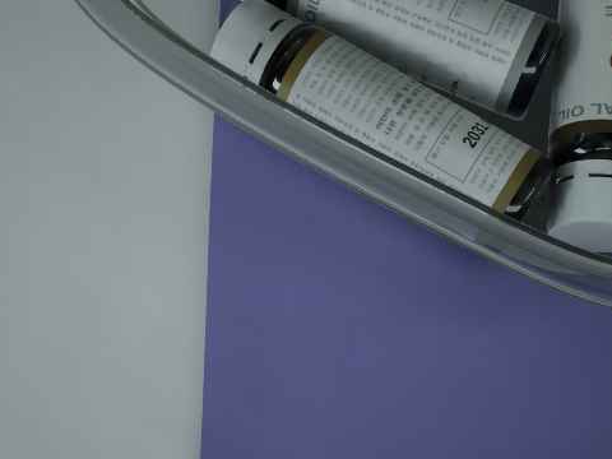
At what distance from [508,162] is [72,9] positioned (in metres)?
0.118

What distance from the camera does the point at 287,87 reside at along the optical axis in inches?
7.91

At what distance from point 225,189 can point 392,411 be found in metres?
0.064

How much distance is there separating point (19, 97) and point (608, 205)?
0.141 metres

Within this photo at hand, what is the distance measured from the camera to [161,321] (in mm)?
211

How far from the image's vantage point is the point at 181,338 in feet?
0.687

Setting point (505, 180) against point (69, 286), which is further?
point (69, 286)

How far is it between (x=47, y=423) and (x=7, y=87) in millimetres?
83

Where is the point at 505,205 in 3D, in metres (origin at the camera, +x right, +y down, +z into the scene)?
(0.041, -0.005, 0.189)

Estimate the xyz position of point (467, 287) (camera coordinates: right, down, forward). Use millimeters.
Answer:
(36, 13, 208)

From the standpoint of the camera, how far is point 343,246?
21.2cm

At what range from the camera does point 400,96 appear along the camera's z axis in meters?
0.197

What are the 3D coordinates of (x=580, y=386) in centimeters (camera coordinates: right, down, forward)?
(6.0, 3.4, 20.0)

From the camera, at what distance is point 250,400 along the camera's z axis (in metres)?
0.202

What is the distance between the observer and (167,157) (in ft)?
0.733

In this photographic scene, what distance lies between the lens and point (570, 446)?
0.644 ft

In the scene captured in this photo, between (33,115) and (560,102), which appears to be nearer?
(560,102)

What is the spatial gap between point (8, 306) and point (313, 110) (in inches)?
3.24

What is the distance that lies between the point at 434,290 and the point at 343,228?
25mm

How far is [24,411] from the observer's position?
0.206 metres
